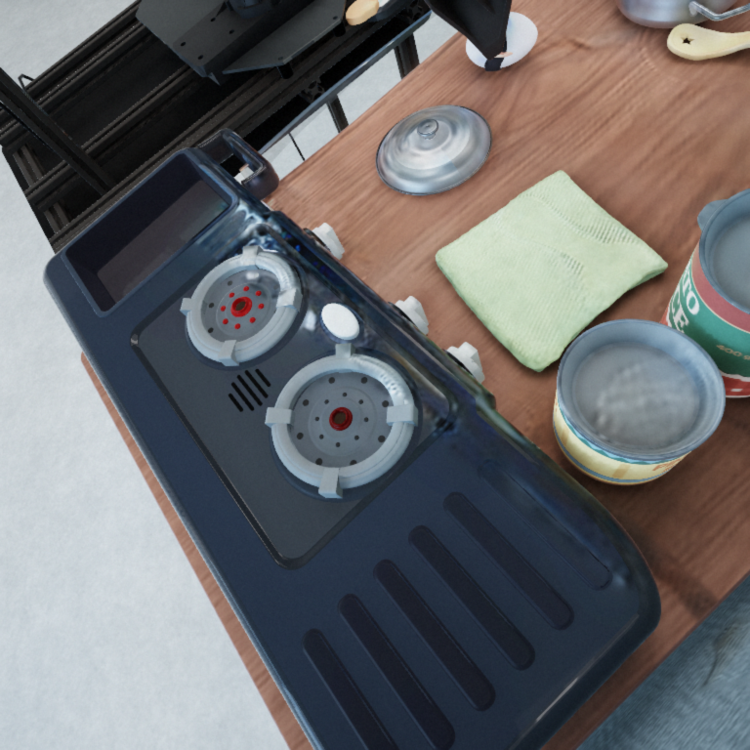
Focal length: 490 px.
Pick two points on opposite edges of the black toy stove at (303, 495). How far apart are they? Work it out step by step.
Actual span ~ 17.2 cm
Endpoints: (216, 581), (450, 353)
Span in pixels = sqrt((450 - 216)**2 + (581 - 353)**2) = 327 px
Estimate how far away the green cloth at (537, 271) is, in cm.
31.5
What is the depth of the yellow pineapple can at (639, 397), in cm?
24.1
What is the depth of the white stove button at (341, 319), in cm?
29.8
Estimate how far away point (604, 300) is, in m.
0.29
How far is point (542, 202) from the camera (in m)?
0.33
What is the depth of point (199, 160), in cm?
39.6
